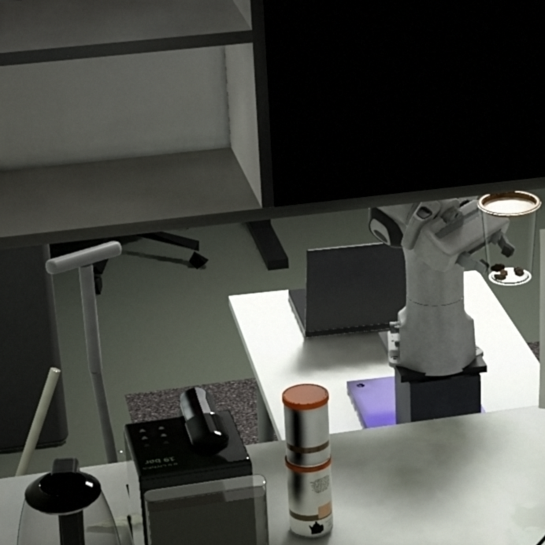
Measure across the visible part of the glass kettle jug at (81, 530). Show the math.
Real size ≈ 14.8 cm
Edges: (18, 530), (117, 530)
Size in the image = 117 - 18 = 99 px
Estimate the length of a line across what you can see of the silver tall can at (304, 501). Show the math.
Real size ≈ 7.2 cm
Edges: (288, 502), (332, 500)
Size in the image = √((332 - 288)² + (502 - 500)²) = 44 px
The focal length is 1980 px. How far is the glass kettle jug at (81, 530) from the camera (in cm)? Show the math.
Depth = focal length × real size / size in the image = 1980 × 14.8 / 99 = 296.0 cm
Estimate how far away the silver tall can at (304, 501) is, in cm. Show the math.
Depth = focal length × real size / size in the image = 1980 × 7.2 / 44 = 324.0 cm
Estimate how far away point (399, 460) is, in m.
3.494
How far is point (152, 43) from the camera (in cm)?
262.9
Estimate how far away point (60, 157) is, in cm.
294.7
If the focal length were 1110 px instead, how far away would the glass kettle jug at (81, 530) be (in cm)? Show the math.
Depth = focal length × real size / size in the image = 1110 × 14.8 / 99 = 165.9 cm
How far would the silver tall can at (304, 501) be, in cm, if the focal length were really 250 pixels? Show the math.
Depth = focal length × real size / size in the image = 250 × 7.2 / 44 = 40.9 cm
